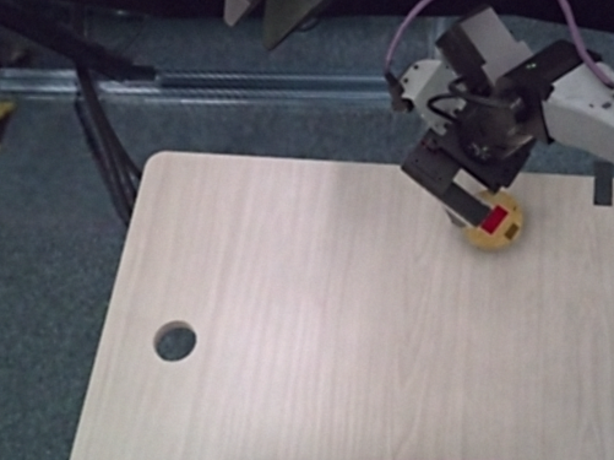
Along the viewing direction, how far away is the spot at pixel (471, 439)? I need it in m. 1.048
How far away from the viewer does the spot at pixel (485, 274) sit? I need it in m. 1.136
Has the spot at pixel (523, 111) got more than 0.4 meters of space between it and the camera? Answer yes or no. yes
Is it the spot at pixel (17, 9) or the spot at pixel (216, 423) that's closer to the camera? spot at pixel (216, 423)
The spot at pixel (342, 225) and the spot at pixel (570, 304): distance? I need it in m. 0.275
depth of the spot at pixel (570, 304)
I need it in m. 1.108
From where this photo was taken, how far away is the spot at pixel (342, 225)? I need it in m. 1.186
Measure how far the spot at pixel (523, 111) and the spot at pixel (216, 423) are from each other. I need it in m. 0.479
